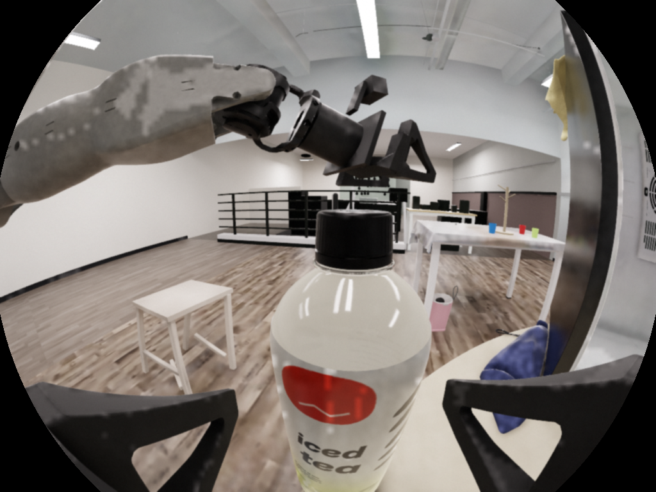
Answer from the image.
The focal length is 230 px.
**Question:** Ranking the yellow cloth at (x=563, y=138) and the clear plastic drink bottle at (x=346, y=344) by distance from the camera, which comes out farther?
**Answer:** the yellow cloth

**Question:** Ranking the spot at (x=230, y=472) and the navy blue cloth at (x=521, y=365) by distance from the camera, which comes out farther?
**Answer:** the spot at (x=230, y=472)

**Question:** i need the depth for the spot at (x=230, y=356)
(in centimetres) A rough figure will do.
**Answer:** ~114 cm

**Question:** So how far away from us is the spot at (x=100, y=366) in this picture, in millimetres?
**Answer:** ~830 mm

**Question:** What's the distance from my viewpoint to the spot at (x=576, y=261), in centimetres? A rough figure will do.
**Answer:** ~19 cm

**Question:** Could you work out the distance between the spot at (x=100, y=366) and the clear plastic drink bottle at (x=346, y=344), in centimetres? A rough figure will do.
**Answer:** ~185 cm

